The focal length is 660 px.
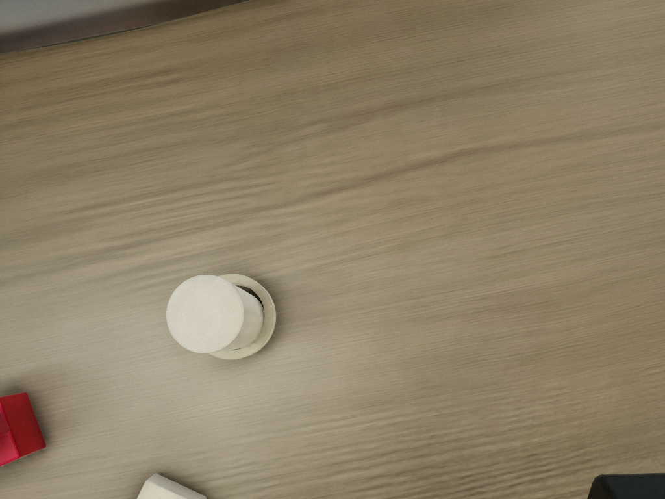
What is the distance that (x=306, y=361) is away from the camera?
33.5 cm

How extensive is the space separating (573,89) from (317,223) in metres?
0.157

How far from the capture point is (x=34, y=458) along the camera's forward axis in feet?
1.074

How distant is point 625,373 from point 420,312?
0.358ft

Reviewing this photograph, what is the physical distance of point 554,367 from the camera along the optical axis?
0.337 meters

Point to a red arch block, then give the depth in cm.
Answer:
(18, 420), 31.0 cm

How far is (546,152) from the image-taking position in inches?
13.83

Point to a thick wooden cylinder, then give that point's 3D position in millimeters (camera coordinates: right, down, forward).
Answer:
(236, 317), at (-36, 25, 245)

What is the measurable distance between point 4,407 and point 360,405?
168 mm

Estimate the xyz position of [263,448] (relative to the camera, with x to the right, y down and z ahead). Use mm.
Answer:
(-35, 100, 329)

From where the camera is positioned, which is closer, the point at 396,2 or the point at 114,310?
the point at 114,310

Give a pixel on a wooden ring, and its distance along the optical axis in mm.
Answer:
(235, 354), 319 mm

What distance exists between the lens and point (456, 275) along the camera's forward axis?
1.122ft

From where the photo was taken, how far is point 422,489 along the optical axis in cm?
32.8

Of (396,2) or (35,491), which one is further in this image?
(396,2)

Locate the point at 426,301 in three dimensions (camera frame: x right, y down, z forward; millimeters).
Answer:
(49, 27, 340)

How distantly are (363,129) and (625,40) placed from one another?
0.153 metres

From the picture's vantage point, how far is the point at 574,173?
0.350m

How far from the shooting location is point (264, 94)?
1.160 feet
